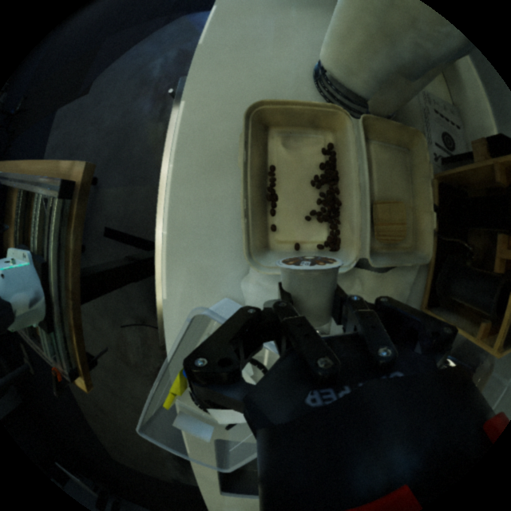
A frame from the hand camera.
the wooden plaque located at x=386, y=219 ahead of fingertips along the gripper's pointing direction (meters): 0.13
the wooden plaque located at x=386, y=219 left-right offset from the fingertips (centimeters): right: 15
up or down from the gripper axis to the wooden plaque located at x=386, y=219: up
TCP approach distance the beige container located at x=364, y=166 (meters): 0.11
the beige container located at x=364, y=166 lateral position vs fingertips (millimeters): right: 102
